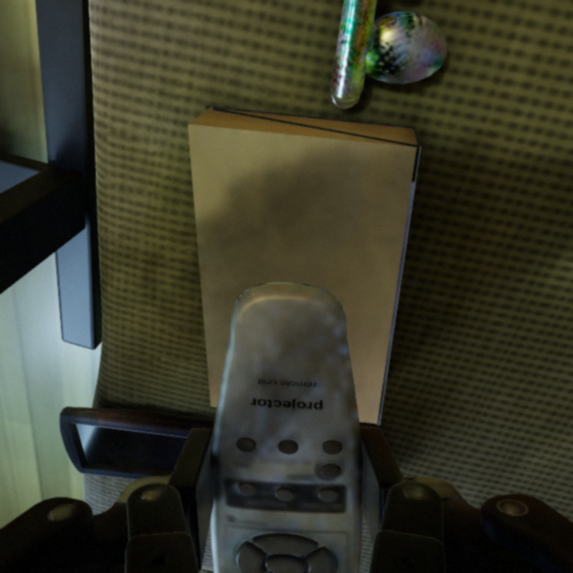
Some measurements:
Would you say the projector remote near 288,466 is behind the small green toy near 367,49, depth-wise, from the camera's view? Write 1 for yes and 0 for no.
0

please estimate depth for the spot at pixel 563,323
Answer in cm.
roughly 30.8 centimetres

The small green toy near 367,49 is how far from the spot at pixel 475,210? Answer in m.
roughly 0.108 metres

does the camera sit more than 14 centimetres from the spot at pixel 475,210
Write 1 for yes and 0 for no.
1

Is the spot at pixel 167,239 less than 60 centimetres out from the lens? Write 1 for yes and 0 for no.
1

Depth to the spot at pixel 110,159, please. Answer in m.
roughly 0.287 metres

